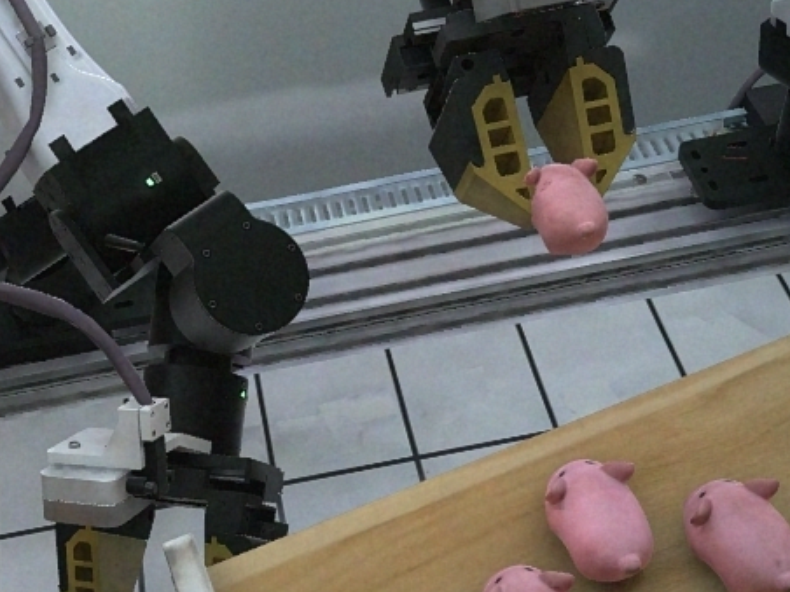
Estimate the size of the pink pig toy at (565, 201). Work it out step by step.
Actual size ~ 4.0 cm
Edges: (558, 164), (576, 254)
Apparent size = sqrt((576 - 558)**2 + (254 - 164)**2) = 92 px
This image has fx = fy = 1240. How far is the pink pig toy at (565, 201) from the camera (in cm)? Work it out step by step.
Distance = focal length * actual size / apparent size = 1240 * 4.0 / 92 = 53.9 cm
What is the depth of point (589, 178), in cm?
53.3
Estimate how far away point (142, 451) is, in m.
0.56
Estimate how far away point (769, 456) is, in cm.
46.4
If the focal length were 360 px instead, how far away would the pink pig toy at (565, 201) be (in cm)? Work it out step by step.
Distance = focal length * actual size / apparent size = 360 * 4.0 / 92 = 15.7 cm
